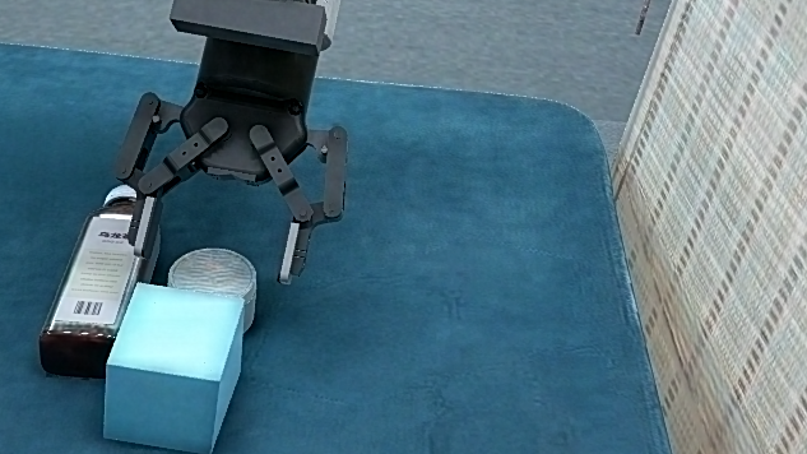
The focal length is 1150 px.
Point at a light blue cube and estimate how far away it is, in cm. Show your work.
Pixel: (162, 371)
Opposite edges: (161, 447), (185, 289)
Size in pixels = √((185 - 161)² + (447 - 289)²) = 160 px
Physical size ≈ 9.7 cm
Depth = focal length × physical size / size in pixels = 1150 × 9.7 / 160 = 69.7 cm
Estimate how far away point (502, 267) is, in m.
0.907
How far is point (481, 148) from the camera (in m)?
1.044
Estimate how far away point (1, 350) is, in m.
0.762
